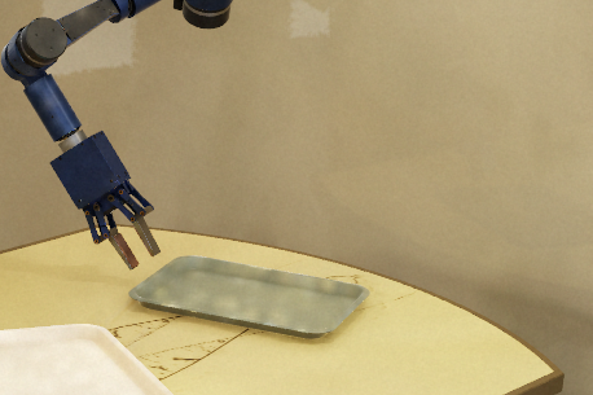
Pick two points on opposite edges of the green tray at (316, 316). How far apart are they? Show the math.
Physical size ≈ 30.4 cm
Edges: (146, 278), (349, 314)
Size in the image = √((349 - 146)² + (314 - 278)²) = 206 px
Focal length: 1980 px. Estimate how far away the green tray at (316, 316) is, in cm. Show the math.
Depth = focal length × physical size / size in the image = 1980 × 30.4 / 206 = 292.2 cm
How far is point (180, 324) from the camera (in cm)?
272.7
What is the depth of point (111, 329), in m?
2.69
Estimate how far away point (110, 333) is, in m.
2.62
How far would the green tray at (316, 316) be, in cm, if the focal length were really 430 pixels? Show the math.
Depth = focal length × physical size / size in the image = 430 × 30.4 / 206 = 63.5 cm
